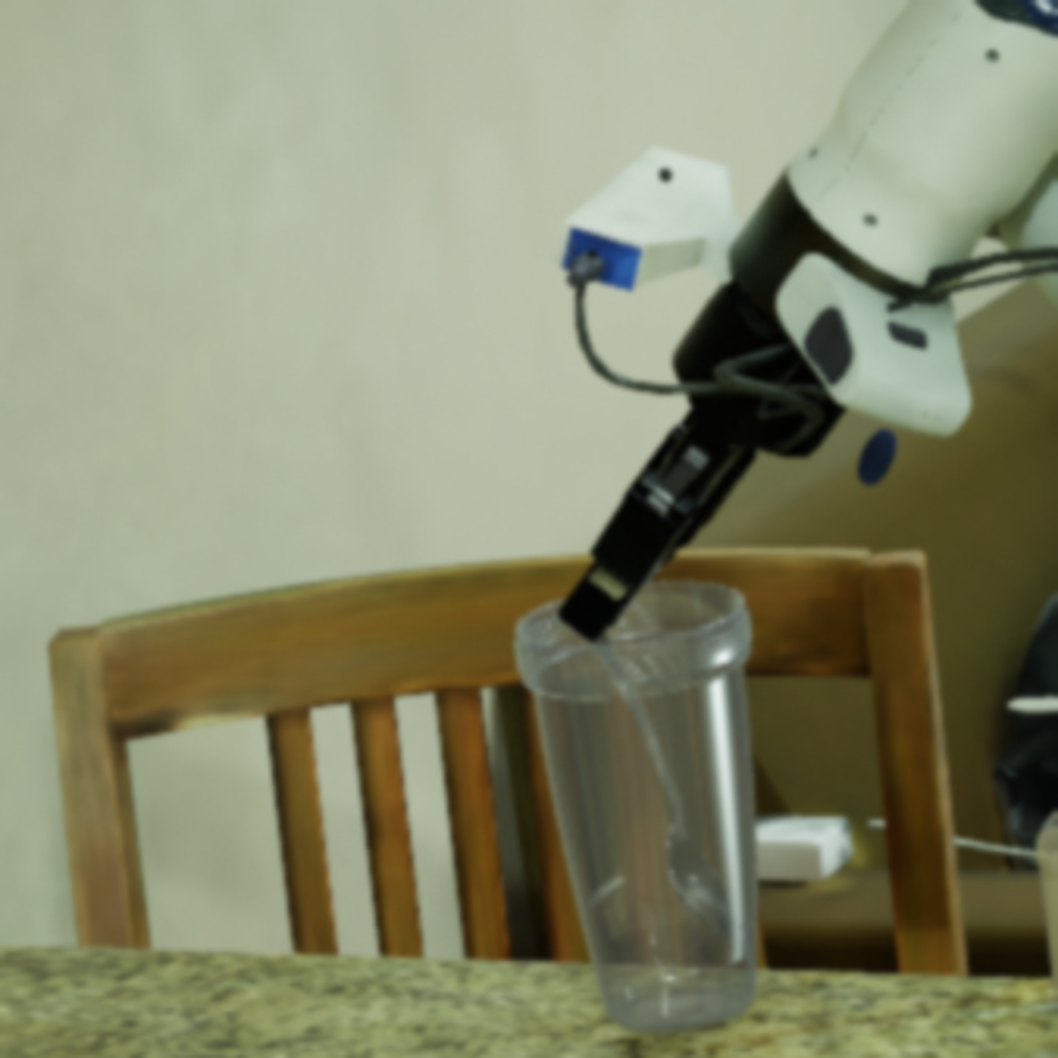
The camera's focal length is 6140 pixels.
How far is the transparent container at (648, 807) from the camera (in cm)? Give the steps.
Physical span ≈ 8.7 cm
Edges: (554, 810), (753, 804)
Span in pixels = √((753 − 554)² + (810 − 804)²) = 199 px
Depth = focal length × physical span ÷ span in pixels = 6140 × 8.7 ÷ 199 = 268.4 cm
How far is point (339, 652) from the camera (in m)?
3.27
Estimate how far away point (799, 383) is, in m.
2.59
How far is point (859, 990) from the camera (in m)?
2.73
